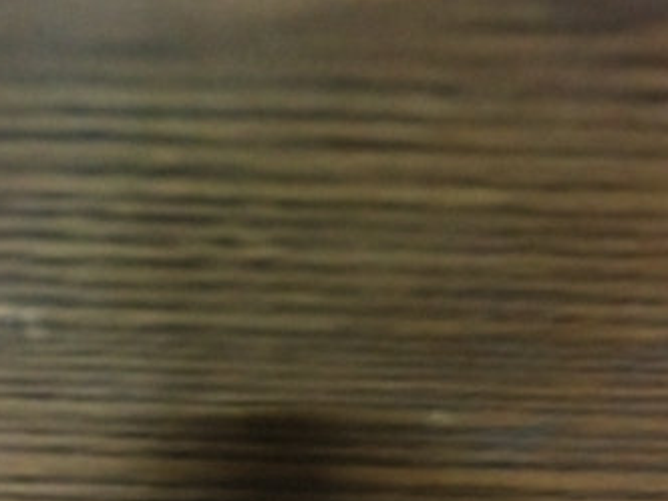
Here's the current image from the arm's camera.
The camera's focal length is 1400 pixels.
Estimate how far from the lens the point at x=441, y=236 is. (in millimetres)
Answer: About 129mm from the camera.
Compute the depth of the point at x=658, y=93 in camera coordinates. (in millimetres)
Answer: I'd estimate 120mm.
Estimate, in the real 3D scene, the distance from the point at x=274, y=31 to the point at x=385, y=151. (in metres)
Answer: Around 0.016m.
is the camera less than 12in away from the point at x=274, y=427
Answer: Yes.
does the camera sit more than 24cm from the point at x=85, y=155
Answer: No.
